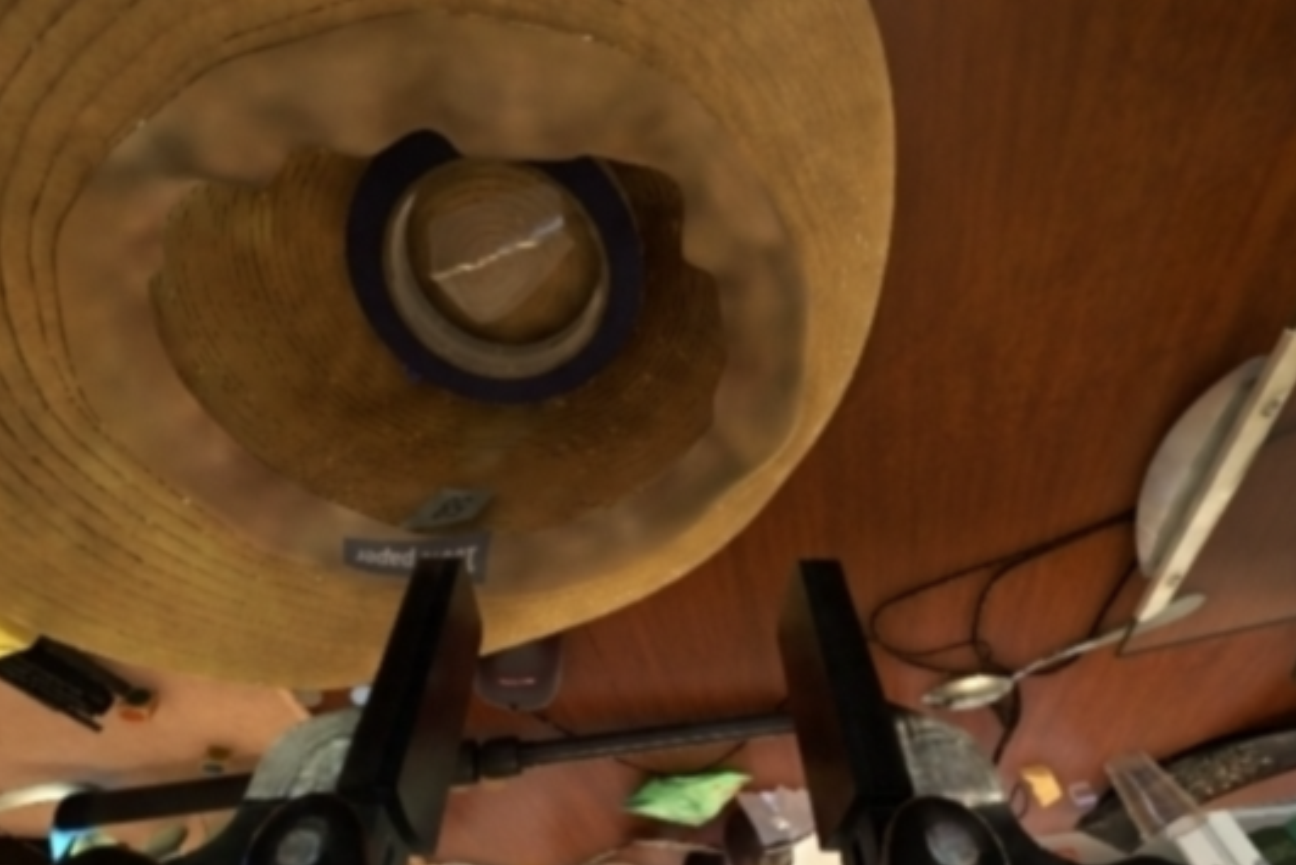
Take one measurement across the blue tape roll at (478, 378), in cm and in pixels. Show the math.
Actual span ≈ 10.8 cm
Edges: (346, 249), (642, 294)
Span in the image = √((642 − 346)² + (294 − 249)²) = 299 px
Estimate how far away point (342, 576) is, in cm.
22.9
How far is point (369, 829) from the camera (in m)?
0.072
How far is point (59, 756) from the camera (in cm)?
48.0
